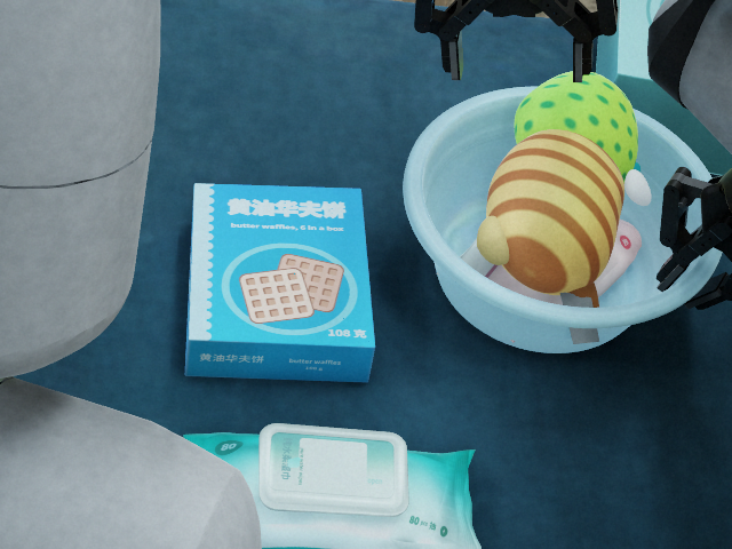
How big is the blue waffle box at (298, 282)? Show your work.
Actual size ≈ 13.8 cm
Endpoints: (188, 279), (369, 285)
Size in the image = √((369 - 188)² + (285 - 279)²) = 181 px
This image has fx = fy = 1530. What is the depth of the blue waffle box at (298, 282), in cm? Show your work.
Depth = focal length × actual size / size in the image = 1530 × 13.8 / 181 = 116.7 cm
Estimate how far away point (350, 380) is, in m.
1.169
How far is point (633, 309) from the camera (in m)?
1.126
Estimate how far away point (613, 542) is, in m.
1.106
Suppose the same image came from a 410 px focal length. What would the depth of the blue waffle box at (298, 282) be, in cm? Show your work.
Depth = focal length × actual size / size in the image = 410 × 13.8 / 181 = 31.3 cm
